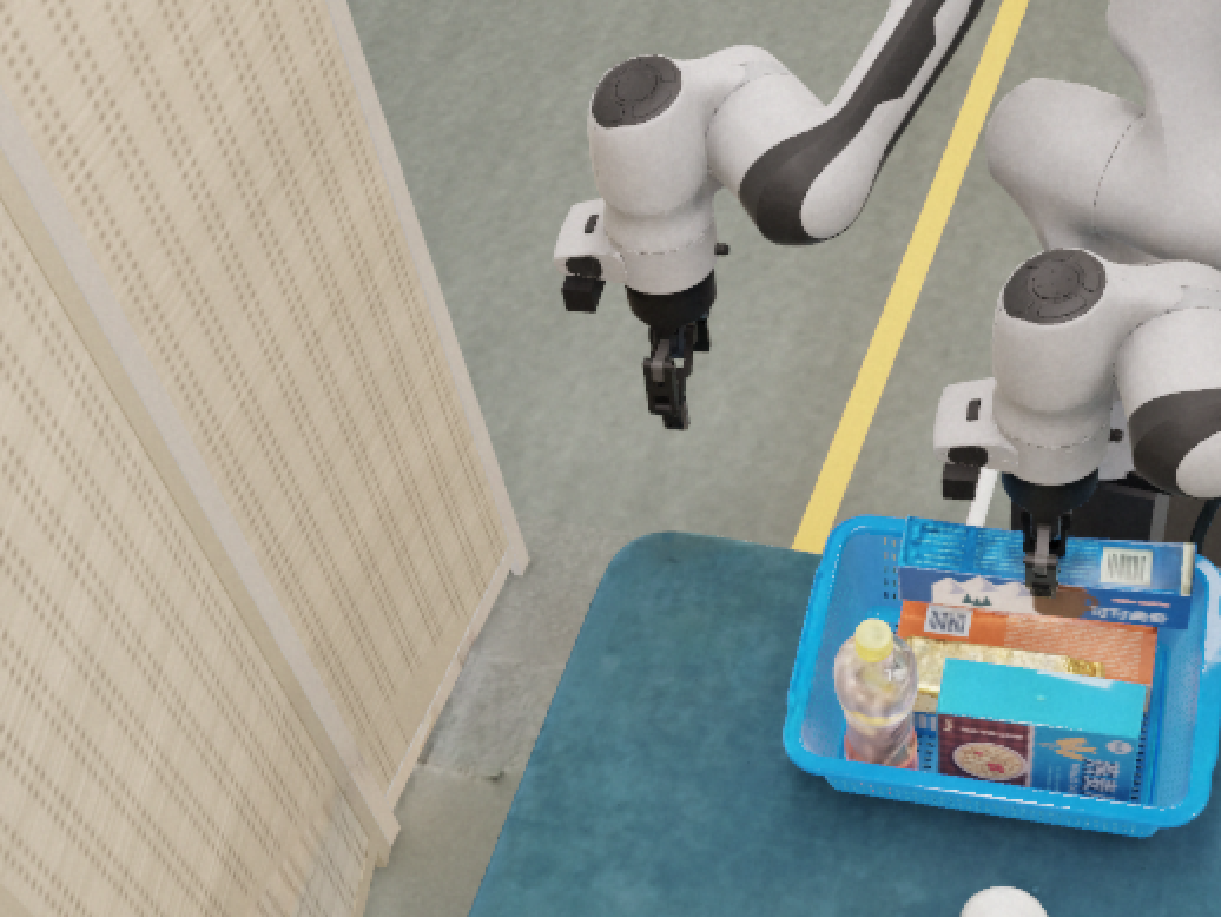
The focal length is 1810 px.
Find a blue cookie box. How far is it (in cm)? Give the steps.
Pixel: (967, 555)
Opposite edges: (898, 559), (1192, 586)
Apparent span = √((1192 − 898)² + (586 − 559)²) = 295 px
Physical span ≈ 24.0 cm
Distance from the camera = focal length × physical span / apparent span = 1810 × 24.0 / 295 = 147.3 cm
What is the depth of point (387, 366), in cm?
219.2
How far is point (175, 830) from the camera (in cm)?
182.8
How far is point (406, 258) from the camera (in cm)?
217.9
